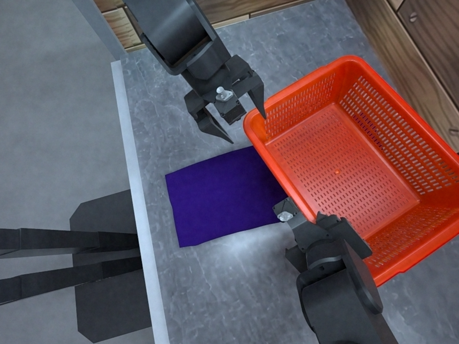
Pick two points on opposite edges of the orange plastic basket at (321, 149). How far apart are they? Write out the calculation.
Physical span: about 36.4 cm
Edges: (285, 87), (441, 246)
Apparent span = sqrt((441 - 285)^2 + (246 - 87)^2) = 223 px
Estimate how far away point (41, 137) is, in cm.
156.0
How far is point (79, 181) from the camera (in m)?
1.46
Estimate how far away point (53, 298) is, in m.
1.27
